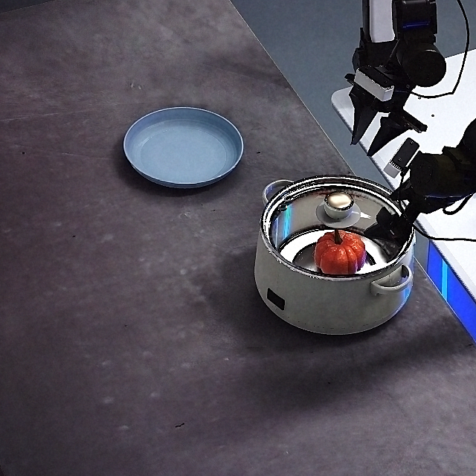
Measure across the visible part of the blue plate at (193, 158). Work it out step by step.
True size ≈ 19.7 cm
Edge pixels: (123, 147), (243, 147)
Apparent size = 243 − 123 = 120 px
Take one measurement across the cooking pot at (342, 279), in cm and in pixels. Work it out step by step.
True size ≈ 25.7 cm
Edge pixels: (254, 273), (412, 285)
Apparent size = √((412 − 254)² + (285 − 273)²) = 158 px
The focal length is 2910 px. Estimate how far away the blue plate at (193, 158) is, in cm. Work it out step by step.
Depth = focal length × true size ÷ apparent size = 2910 × 19.7 ÷ 120 = 477.7 cm
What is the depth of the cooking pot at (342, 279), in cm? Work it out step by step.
Depth = focal length × true size ÷ apparent size = 2910 × 25.7 ÷ 158 = 473.3 cm
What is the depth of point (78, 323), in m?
4.51
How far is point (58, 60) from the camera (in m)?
4.99
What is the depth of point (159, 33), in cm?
506.1
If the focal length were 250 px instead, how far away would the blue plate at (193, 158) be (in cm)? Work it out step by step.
Depth = focal length × true size ÷ apparent size = 250 × 19.7 ÷ 120 = 41.0 cm
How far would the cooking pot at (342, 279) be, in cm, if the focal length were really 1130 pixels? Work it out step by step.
Depth = focal length × true size ÷ apparent size = 1130 × 25.7 ÷ 158 = 183.8 cm
